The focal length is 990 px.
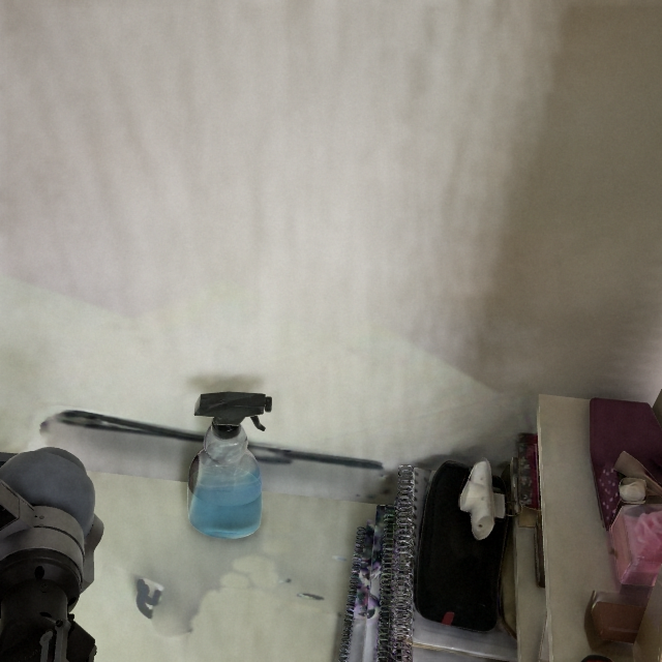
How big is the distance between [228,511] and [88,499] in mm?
375

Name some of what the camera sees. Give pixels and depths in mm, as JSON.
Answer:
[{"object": "notebook", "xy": [389, 657], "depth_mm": 1125}, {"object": "black pouch", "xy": [450, 577], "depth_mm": 1114}, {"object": "clear spray bottle", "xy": [221, 487], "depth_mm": 1187}]

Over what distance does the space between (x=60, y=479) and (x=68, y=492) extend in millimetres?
14

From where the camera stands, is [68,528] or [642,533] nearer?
[68,528]

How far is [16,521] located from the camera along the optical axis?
2.580 feet

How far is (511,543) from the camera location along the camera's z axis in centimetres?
116.5

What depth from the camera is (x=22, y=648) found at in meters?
0.72

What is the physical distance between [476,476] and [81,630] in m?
0.59

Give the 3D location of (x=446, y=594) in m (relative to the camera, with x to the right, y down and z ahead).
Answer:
(0.128, 0.293, 1.102)

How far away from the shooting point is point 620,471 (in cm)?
102.0

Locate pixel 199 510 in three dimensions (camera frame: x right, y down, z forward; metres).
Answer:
(-0.165, 0.225, 1.240)

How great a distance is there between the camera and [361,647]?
117.1 centimetres

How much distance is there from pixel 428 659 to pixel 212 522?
0.32 metres

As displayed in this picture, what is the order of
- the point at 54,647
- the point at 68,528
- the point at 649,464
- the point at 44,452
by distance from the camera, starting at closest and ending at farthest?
the point at 54,647 → the point at 68,528 → the point at 44,452 → the point at 649,464

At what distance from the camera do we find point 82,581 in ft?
2.62

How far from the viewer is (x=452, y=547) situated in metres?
1.14

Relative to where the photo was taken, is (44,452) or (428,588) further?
(428,588)

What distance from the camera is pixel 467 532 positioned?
1.15 m
